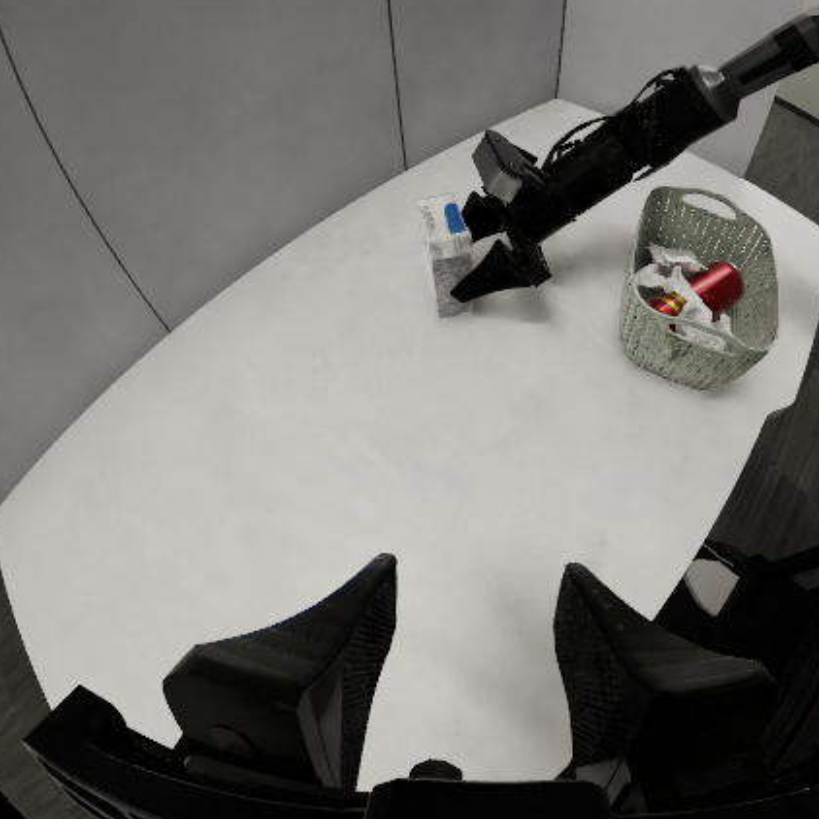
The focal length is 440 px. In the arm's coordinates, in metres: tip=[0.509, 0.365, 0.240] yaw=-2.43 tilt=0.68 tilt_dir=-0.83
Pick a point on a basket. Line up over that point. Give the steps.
Basket: pixel (684, 365)
Spot straight below the gripper: (477, 605)
Error right in the picture ≈ 0.178 m
Error up in the picture ≈ 0.196 m
Picture right, in the arm's axes = (cos(yaw), sin(yaw)) = (cos(-2.43), sin(-2.43)) = (-0.757, -0.653)
Picture up, in the arm's axes = (-sin(yaw), cos(yaw)) = (0.653, -0.757)
Move = error right * picture right + error up * picture up = 0.178 * (-0.757, -0.653) + 0.196 * (0.653, -0.757) = (-0.007, -0.265) m
New position = tip + move = (0.509, 0.365) + (-0.007, -0.265) = (0.502, 0.100) m
Distance to move = sqrt((-0.007)^2 + (-0.265)^2) = 0.265 m
Lined up to begin with (within 0.02 m)? 0.265 >= 0.02, so no
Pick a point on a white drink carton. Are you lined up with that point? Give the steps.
White drink carton: pixel (443, 255)
Spot straight below the gripper: (477, 605)
Error right in the picture ≈ -0.041 m
Error up in the picture ≈ 0.272 m
Picture right, in the arm's axes = (cos(yaw), sin(yaw)) = (cos(-2.43), sin(-2.43)) = (-0.757, -0.653)
Picture up, in the arm's axes = (-sin(yaw), cos(yaw)) = (0.653, -0.757)
Move = error right * picture right + error up * picture up = -0.041 * (-0.757, -0.653) + 0.272 * (0.653, -0.757) = (0.209, -0.179) m
New position = tip + move = (0.509, 0.365) + (0.209, -0.179) = (0.718, 0.186) m
Distance to move = sqrt(0.209^2 + (-0.179)^2) = 0.275 m
Lined up (within 0.02 m)? 0.275 >= 0.02, so no
